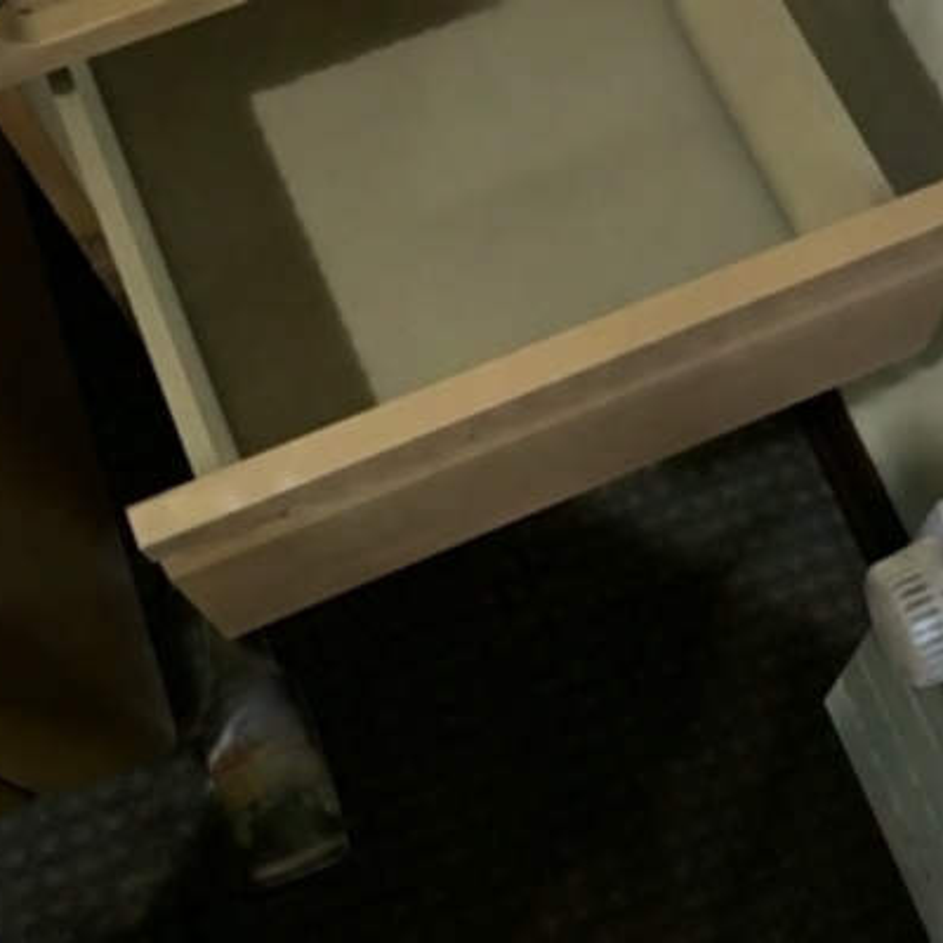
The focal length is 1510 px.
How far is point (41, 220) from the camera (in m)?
1.405
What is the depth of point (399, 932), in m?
1.184
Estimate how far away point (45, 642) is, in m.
0.859
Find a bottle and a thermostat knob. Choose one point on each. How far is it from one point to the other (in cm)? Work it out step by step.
Bottle: at (267, 781), depth ≈ 116.8 cm
Thermostat knob: at (925, 623), depth ≈ 65.8 cm
Offset in the image plane ≈ 43.7 cm
Depth offset = 116.8 − 65.8 = 51.0 cm
Distance = √(offset in the image plane² + depth offset²) = √(43.7² + 51.0²) = 67.2 cm
